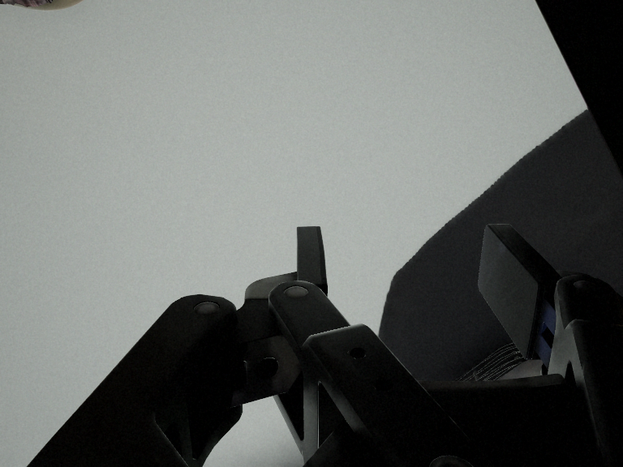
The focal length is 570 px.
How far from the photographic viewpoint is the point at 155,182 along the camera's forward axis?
331 millimetres

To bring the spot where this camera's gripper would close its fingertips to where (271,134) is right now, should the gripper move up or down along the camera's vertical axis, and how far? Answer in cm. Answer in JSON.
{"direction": "up", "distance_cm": 5.9}

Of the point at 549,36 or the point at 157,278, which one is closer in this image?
the point at 549,36

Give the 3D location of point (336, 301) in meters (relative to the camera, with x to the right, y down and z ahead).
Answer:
(0.014, 0.040, 0.335)

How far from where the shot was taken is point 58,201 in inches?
13.62

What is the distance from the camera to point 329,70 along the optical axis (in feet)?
0.962

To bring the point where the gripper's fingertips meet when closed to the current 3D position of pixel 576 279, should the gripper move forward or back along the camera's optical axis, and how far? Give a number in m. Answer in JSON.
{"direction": "back", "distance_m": 0.045}

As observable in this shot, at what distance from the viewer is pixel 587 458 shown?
8.1 cm

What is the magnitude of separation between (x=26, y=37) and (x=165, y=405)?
0.968 feet

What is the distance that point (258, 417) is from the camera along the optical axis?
0.371m

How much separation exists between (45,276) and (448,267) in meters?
0.250

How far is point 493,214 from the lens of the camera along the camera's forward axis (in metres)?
0.302

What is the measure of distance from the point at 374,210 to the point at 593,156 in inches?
4.43

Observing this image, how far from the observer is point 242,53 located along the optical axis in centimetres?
29.8

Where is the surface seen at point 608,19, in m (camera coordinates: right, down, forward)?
(0.473, -0.341, 0.910)

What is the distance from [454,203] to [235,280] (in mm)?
134

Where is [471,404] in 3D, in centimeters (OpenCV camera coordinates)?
(2.6, 2.8, 9.3)

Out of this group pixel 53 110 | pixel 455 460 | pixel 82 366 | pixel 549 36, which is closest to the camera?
pixel 455 460

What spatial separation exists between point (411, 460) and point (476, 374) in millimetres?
262

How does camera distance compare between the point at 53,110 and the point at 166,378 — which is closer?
the point at 166,378

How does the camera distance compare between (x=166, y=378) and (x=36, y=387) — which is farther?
(x=36, y=387)

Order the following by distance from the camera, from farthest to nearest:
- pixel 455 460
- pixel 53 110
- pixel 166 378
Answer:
pixel 53 110
pixel 166 378
pixel 455 460

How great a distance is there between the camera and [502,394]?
95mm

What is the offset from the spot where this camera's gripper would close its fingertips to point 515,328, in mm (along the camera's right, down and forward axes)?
(25, 18, -26)

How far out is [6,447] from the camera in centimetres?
42.0

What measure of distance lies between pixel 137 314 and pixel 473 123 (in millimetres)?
232

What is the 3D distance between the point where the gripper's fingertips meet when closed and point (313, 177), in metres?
0.149
